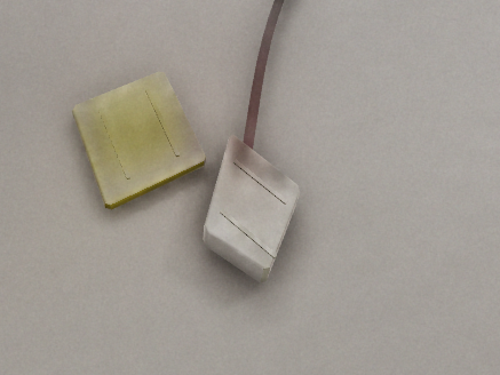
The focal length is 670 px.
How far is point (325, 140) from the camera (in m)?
0.144
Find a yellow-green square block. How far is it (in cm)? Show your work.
Pixel: (133, 142)
Edge pixels: (88, 160), (185, 114)
Apparent span = √((185 - 88)² + (160 - 114)²) = 107 px
True span ≈ 2.2 cm
Depth = focal length × true span / apparent span = 670 × 2.2 / 107 = 13.8 cm
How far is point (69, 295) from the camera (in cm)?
12.0
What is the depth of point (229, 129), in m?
0.144
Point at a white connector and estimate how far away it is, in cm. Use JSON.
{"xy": [253, 242], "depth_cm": 12.1}
